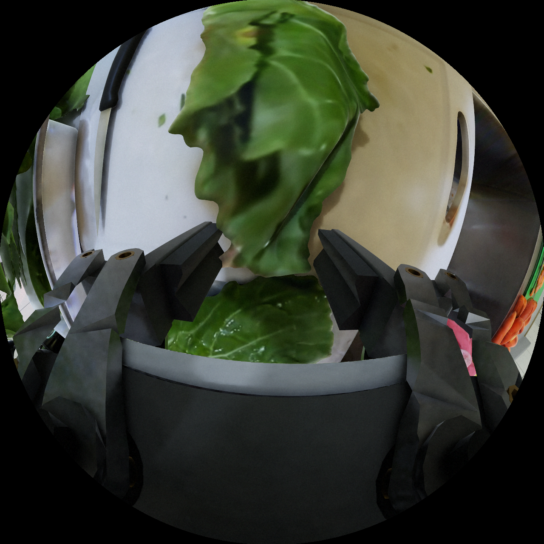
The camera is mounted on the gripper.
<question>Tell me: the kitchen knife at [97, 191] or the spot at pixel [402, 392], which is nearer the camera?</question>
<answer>spot at pixel [402, 392]</answer>
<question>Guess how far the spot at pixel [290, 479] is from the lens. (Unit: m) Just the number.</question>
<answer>0.010</answer>
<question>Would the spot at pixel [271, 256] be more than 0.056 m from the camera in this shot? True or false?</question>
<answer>true</answer>
